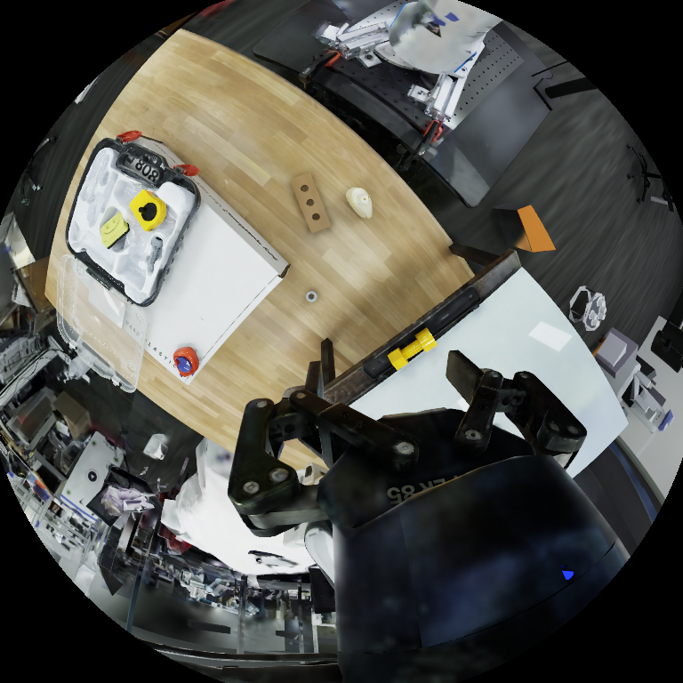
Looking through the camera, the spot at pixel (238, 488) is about 6.3 cm away.
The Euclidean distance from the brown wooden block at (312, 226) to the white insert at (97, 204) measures 42.4 cm.
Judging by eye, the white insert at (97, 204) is 23.4 cm from the camera.
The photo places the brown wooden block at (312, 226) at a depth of 43.1 cm.
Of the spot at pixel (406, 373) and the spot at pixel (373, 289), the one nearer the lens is the spot at pixel (406, 373).
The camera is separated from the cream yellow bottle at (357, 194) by 35.2 cm.
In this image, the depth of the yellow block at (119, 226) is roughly 24.9 cm.
